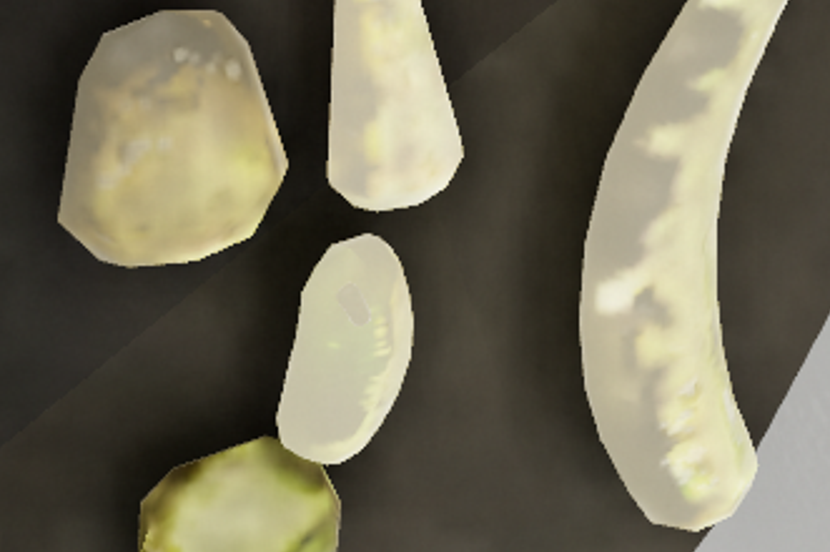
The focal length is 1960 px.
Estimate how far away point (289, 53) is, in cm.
19.9
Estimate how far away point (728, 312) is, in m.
0.240
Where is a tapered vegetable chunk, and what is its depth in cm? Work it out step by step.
Pixel: (397, 106)
Endpoints: (330, 71), (440, 71)
Apparent size = 440 - 330 = 110 px
Physical size ≈ 1.1 cm
Distance = focal length × physical size / apparent size = 1960 × 1.1 / 110 = 19.6 cm
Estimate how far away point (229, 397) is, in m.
0.225
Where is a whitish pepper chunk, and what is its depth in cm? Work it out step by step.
Pixel: (342, 407)
Endpoints: (328, 464), (373, 235)
Apparent size = √((373 - 328)² + (464 - 235)²) = 233 px
Physical size ≈ 2.6 cm
Distance = focal length × physical size / apparent size = 1960 × 2.6 / 233 = 21.9 cm
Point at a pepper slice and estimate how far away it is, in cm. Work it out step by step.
Pixel: (166, 194)
Endpoints: (173, 10), (173, 263)
Apparent size = 263 - 10 = 253 px
Physical size ≈ 2.5 cm
Distance = focal length × physical size / apparent size = 1960 × 2.5 / 253 = 19.4 cm
